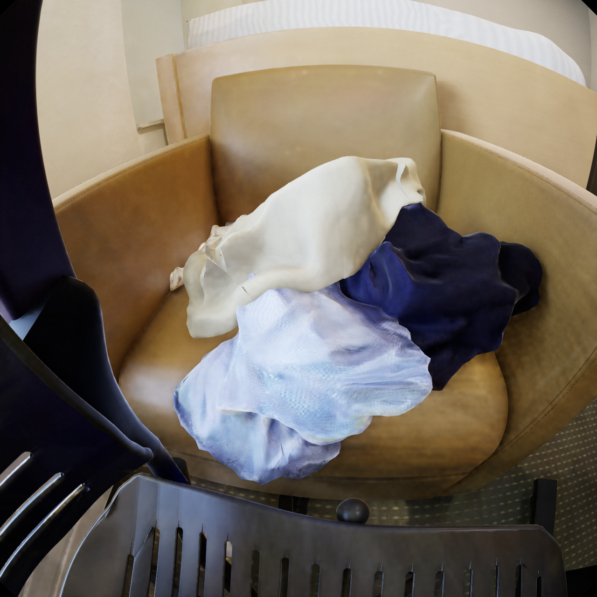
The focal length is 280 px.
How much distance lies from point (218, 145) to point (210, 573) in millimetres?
764

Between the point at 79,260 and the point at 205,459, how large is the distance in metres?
0.365

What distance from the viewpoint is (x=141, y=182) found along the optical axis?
395 mm

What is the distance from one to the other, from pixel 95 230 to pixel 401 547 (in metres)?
0.491

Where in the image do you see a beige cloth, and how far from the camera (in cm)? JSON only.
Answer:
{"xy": [291, 248], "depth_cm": 32.3}

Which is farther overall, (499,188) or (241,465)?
(499,188)

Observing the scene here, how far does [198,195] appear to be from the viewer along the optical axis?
23.62 inches

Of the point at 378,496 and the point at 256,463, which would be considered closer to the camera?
the point at 256,463

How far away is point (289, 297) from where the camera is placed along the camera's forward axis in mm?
300

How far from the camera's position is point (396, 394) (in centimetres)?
17.3

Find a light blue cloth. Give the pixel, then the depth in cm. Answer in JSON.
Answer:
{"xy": [254, 394], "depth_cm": 24.8}

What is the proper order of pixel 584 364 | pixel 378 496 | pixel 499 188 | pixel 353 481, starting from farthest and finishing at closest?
pixel 378 496
pixel 353 481
pixel 499 188
pixel 584 364

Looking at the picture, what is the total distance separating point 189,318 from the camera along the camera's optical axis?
380mm

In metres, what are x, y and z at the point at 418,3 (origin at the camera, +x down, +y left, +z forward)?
(-0.940, -0.382, 0.485)

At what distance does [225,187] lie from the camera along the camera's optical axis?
2.106 feet

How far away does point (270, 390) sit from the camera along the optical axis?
252 mm

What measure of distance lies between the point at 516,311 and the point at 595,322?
0.101m

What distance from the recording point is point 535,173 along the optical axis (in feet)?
0.775

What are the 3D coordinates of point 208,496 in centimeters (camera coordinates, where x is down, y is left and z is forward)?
(17.3, 7.9, 19.7)
